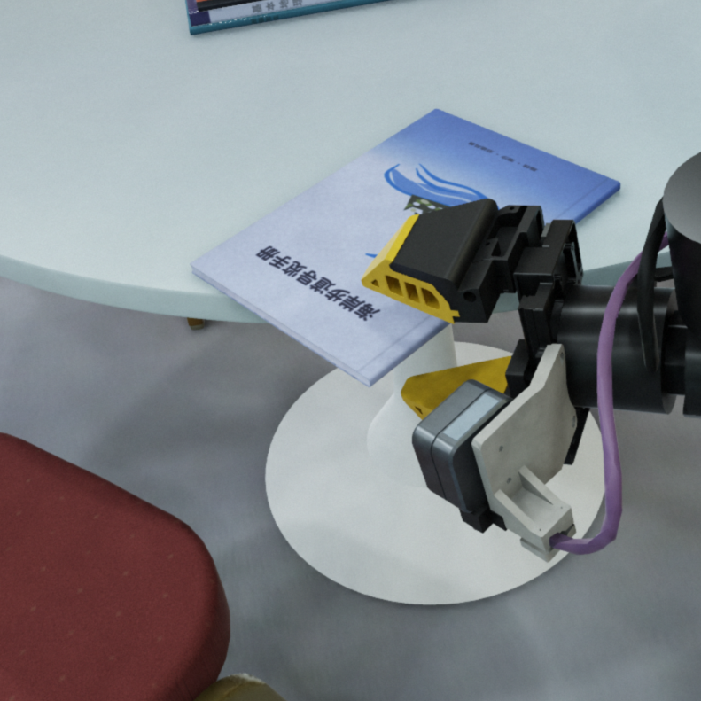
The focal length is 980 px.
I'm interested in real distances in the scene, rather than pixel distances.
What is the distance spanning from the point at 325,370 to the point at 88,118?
0.882 metres

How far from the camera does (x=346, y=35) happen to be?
76.1cm

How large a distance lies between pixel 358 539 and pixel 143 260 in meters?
0.776

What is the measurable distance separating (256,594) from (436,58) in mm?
782

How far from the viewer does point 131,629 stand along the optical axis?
29.86 inches

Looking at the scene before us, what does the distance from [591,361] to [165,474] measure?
1086 mm

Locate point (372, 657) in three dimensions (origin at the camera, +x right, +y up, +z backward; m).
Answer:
(0.027, -0.370, -1.181)

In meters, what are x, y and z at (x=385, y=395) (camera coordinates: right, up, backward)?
(0.052, -0.066, -1.436)

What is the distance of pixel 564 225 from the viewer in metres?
0.444

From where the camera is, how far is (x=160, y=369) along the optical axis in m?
1.597

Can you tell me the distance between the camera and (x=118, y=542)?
82.2 cm

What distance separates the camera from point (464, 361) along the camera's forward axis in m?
1.497

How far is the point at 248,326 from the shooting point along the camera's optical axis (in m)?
1.651

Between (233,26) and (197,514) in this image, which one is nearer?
(233,26)

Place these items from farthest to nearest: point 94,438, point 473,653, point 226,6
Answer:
point 94,438
point 473,653
point 226,6

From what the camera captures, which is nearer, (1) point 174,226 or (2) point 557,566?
(1) point 174,226

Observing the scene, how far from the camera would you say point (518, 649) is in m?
1.167

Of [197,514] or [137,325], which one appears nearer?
[197,514]

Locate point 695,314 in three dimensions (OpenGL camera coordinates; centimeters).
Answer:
(13.4, 1.4, -38.0)

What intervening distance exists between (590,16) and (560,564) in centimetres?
73.3

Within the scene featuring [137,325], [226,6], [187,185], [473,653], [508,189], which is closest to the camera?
[508,189]

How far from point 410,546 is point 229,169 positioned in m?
0.739

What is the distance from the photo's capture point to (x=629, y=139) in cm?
61.5
